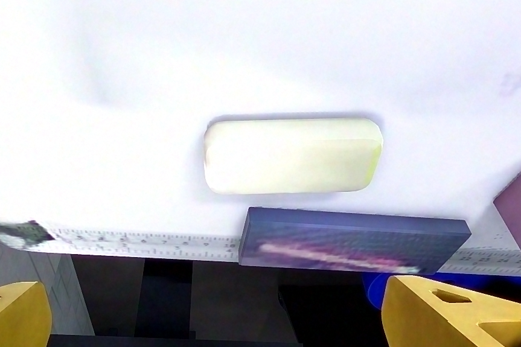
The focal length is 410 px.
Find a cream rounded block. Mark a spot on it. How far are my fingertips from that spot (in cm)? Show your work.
Where the fingertips would meet: pixel (214, 296), depth ≈ 9.2 cm
Cream rounded block: pixel (289, 151), depth ≈ 13.4 cm
Ahead = object depth - fingertip depth = 13.4 - 9.2 = 4.2 cm
Right of the fingertips ≈ 2.4 cm
Down from the fingertips ≈ -3.2 cm
Distance = √(ahead² + right² + down²) = √(4.2² + 2.4² + (-3.2)²) = 5.8 cm
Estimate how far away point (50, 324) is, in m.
0.094
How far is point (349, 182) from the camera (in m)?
0.145
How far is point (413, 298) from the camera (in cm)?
7.9
